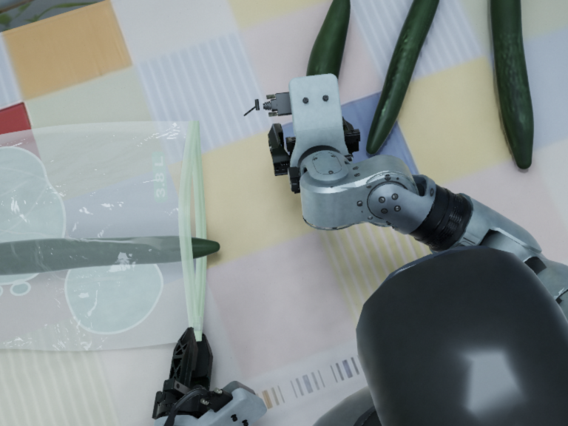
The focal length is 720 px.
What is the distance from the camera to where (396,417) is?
1.166 feet

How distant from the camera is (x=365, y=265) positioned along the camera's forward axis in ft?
2.860

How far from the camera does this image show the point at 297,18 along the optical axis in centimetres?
94.7

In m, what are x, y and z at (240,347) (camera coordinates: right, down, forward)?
(-0.051, 0.158, 0.849)

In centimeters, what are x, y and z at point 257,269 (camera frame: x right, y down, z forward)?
(-3.2, 6.8, 87.0)

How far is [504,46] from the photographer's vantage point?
89.8 cm

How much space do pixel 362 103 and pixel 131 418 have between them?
47.4cm

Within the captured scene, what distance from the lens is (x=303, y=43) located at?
3.081ft

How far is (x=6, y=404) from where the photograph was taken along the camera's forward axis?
834 millimetres

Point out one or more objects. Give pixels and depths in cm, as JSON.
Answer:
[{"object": "clear zipper bag", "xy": [100, 265], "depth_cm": 80.9}, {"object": "green cucumber", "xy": [507, 16], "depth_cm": 90.5}]

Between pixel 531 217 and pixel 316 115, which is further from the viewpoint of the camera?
pixel 531 217

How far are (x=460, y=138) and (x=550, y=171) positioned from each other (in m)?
0.119

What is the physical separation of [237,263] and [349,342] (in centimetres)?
16.3

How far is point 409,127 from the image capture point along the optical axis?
2.994ft

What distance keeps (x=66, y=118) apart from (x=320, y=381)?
17.87 inches

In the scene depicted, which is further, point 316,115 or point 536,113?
point 536,113

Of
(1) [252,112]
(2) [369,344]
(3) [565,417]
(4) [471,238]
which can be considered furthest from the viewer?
(1) [252,112]

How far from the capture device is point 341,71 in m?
0.930
